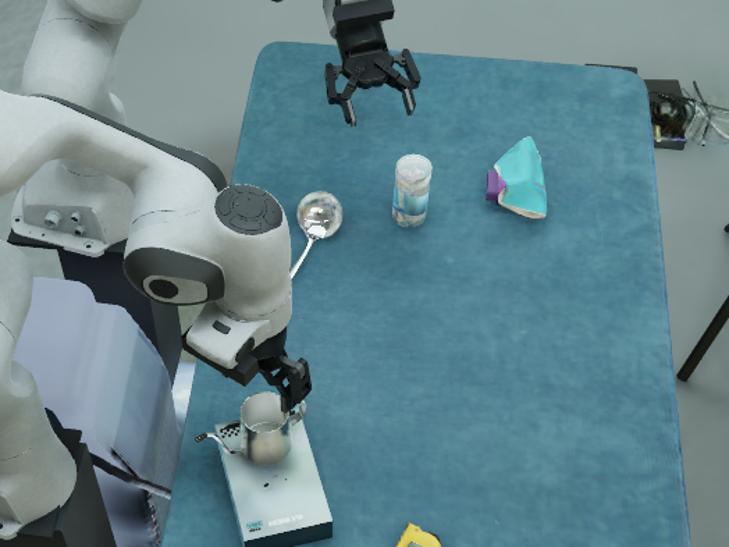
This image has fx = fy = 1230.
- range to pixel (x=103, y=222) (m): 1.89
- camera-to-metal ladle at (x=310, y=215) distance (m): 1.98
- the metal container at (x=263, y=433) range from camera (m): 1.58
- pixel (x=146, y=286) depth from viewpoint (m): 1.30
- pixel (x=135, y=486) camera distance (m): 1.86
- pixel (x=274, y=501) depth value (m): 1.60
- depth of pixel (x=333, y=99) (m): 1.93
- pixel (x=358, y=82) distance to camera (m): 1.94
